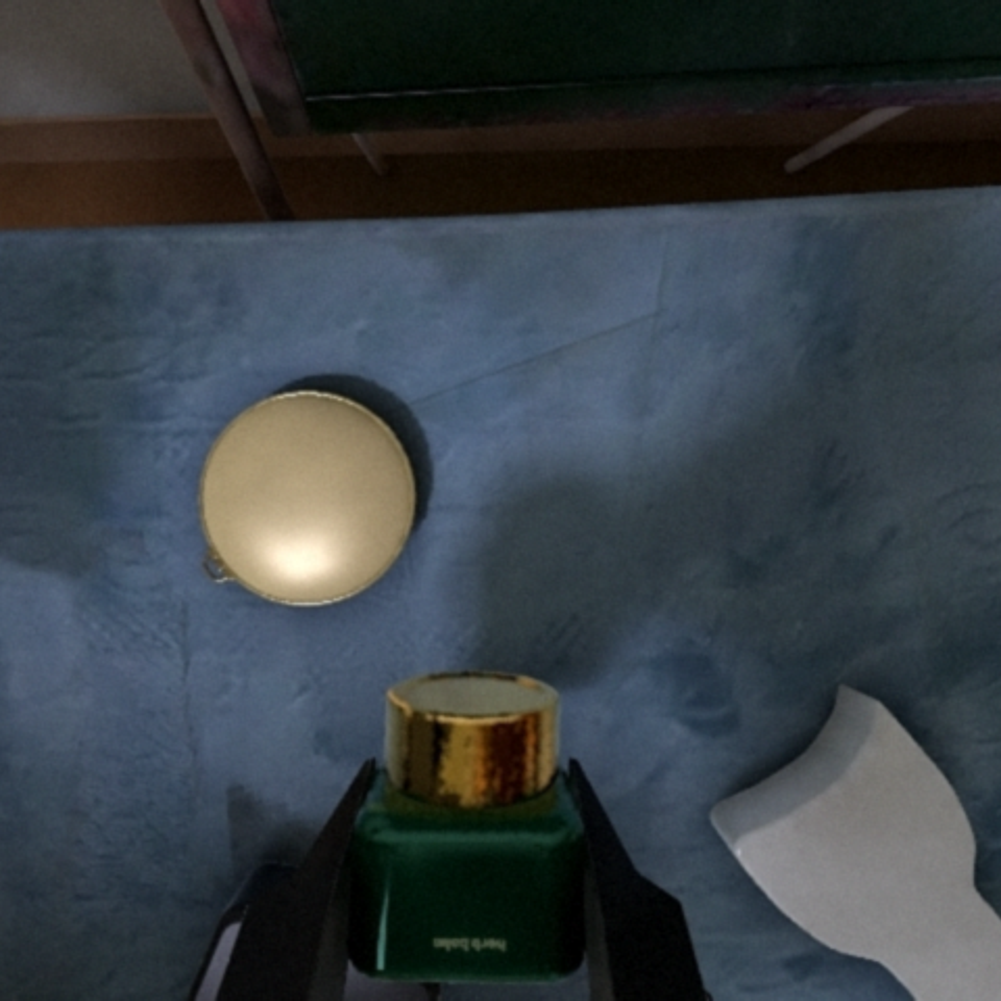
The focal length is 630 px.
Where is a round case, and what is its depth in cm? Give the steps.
Pixel: (311, 501)
Edges: (198, 498), (414, 498)
Apparent size = 414 - 198 = 216 px
Real size ≈ 5.7 cm
Distance from the camera = focal length * real size / apparent size = 630 * 5.7 / 216 = 16.6 cm
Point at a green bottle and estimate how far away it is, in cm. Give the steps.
Pixel: (464, 918)
Edges: (352, 871), (583, 871)
Apparent size = 583 - 352 = 231 px
Real size ≈ 3.6 cm
Distance from the camera = focal length * real size / apparent size = 630 * 3.6 / 231 = 9.8 cm
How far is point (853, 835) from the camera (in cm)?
15.9
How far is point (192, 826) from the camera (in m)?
0.177
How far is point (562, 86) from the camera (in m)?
0.315
